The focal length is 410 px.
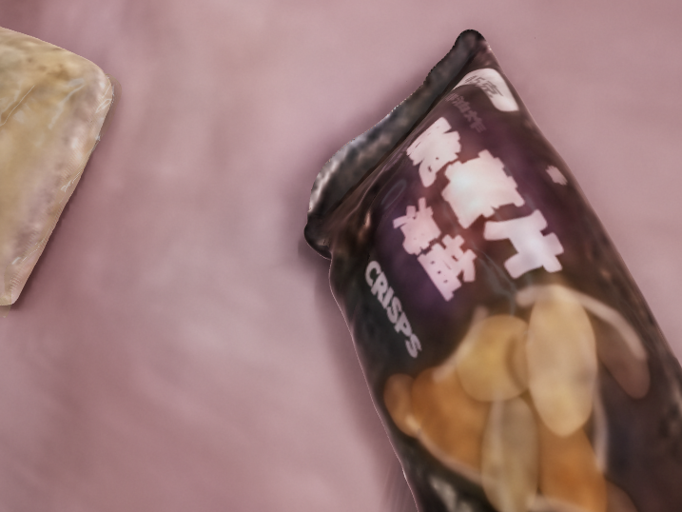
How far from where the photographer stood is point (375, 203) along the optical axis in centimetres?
11.9

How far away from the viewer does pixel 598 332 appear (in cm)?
10.1

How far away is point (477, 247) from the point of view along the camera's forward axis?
10.3cm

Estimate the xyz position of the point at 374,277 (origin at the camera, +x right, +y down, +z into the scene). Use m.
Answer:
(0.010, 0.006, 0.117)

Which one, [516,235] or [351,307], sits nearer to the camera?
[516,235]

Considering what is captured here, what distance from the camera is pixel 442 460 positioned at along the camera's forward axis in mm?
107

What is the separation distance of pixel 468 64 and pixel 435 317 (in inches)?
3.63

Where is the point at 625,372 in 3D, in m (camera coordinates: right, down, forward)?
(0.070, 0.029, 0.101)

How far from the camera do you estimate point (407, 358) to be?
0.11m

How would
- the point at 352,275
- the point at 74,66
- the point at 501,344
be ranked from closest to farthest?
the point at 501,344 → the point at 352,275 → the point at 74,66

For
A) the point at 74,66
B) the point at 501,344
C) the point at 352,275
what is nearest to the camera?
the point at 501,344

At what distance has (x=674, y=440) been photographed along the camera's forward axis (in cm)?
10.4

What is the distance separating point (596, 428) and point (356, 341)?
6.4 cm

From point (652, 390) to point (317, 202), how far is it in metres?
0.11

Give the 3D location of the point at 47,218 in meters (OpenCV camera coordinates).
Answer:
(-0.122, -0.016, 0.166)

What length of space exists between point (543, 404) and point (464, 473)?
2.7 cm

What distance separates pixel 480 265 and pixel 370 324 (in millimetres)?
35

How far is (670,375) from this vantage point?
0.10 meters

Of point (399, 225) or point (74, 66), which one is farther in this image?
point (74, 66)

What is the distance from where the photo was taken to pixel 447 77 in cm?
14.3

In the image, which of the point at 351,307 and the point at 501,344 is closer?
the point at 501,344

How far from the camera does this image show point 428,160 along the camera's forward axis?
0.11 metres

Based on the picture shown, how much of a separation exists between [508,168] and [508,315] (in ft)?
0.13
